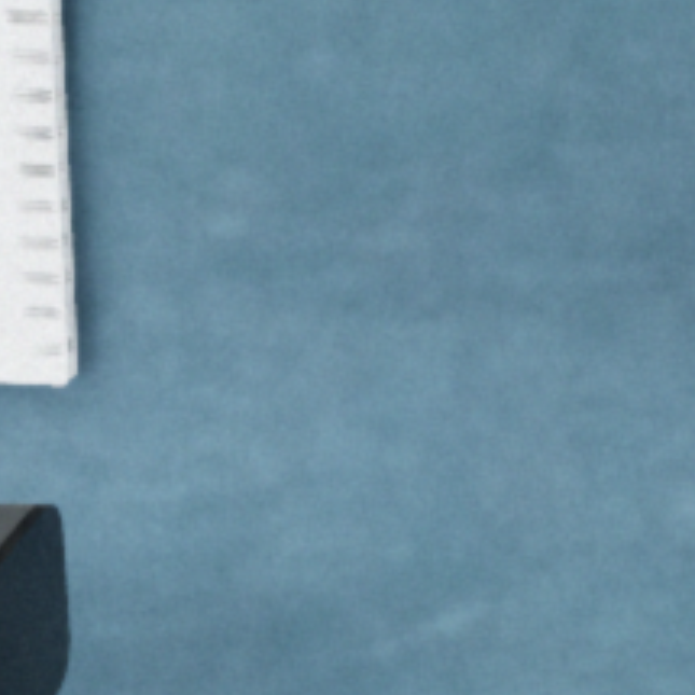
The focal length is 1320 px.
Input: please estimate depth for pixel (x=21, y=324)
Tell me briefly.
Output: Pixel (x=21, y=324) has a depth from the camera of 319 mm.
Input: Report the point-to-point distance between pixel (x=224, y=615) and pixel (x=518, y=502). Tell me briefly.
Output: In the real scene, pixel (x=224, y=615) and pixel (x=518, y=502) are separated by 82 mm, point to point.
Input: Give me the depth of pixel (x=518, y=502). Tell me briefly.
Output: The camera sees pixel (x=518, y=502) at a depth of 328 mm.
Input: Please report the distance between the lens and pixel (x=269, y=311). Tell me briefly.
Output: The estimated depth of pixel (x=269, y=311) from the camera is 321 mm.
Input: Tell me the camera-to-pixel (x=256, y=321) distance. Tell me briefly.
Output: Pixel (x=256, y=321) sits 322 mm from the camera.
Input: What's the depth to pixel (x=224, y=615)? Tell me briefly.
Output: Pixel (x=224, y=615) sits 343 mm from the camera.
